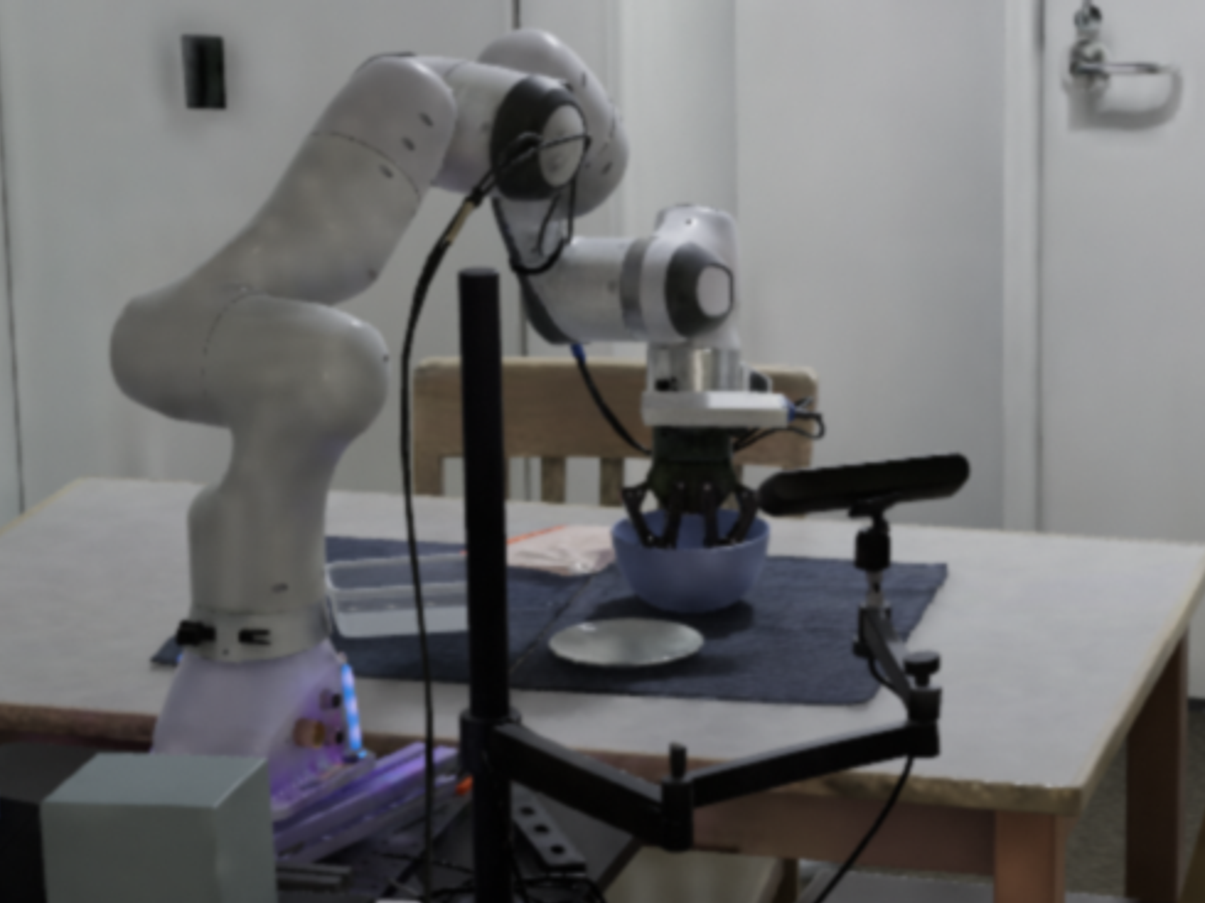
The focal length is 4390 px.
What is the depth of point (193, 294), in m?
3.500
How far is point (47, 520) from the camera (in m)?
4.491
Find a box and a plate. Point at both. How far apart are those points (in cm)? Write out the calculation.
Box: pixel (124, 887), depth ≈ 305.2 cm
Plate: pixel (576, 640), depth ≈ 401.3 cm
Offset in the image plane ≈ 36.2 cm
Depth offset = 401.3 - 305.2 = 96.1 cm
Straight-line distance = √(offset in the image plane² + depth offset²) = √(36.2² + 96.1²) = 102.7 cm
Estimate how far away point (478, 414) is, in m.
3.270
